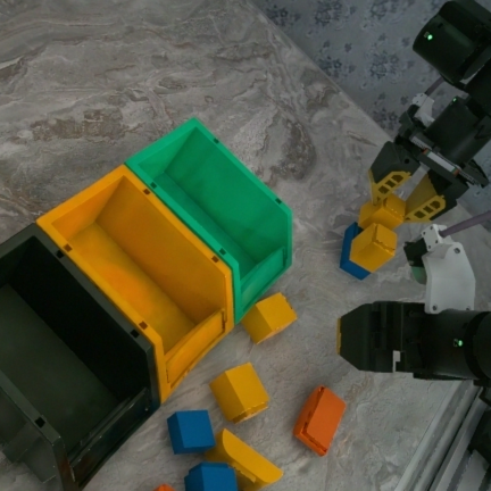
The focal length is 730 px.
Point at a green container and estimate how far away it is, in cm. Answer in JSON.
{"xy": [184, 160], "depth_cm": 78.1}
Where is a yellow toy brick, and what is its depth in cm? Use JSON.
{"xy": [257, 318], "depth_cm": 72.2}
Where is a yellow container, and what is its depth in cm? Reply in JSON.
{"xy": [129, 218], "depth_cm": 69.6}
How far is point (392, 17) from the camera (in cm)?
104.4
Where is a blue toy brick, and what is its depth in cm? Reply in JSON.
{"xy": [190, 425], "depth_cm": 62.5}
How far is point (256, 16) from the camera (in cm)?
106.1
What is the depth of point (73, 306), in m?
0.606
